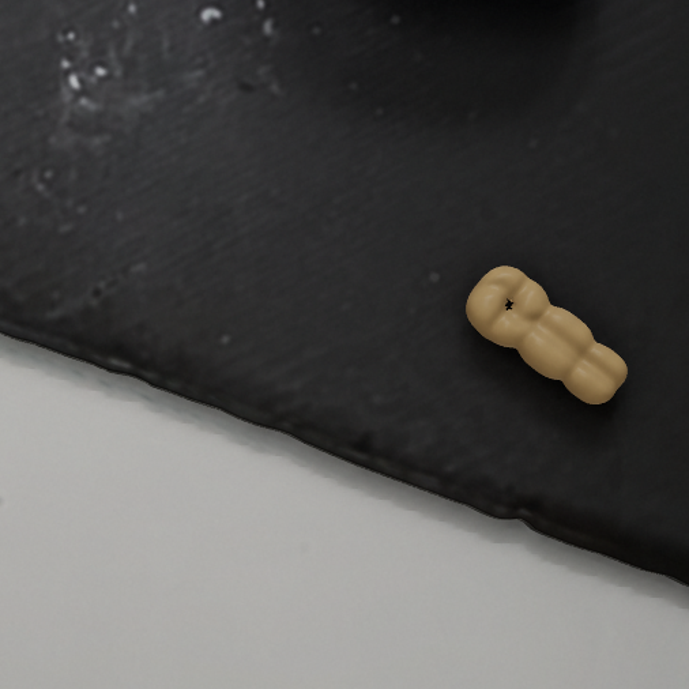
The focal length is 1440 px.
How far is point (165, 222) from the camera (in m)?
0.210
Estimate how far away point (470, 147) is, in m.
0.210
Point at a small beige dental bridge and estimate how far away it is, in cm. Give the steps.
Position in the image: (553, 346)
Endpoints: (476, 284), (616, 389)
Span in the image = √((616 − 476)² + (389 − 284)²) = 175 px
Real span ≈ 2.5 cm
Distance from the camera = focal length × real span / span in the image = 1440 × 2.5 / 175 = 20.6 cm
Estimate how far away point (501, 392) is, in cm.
21.1
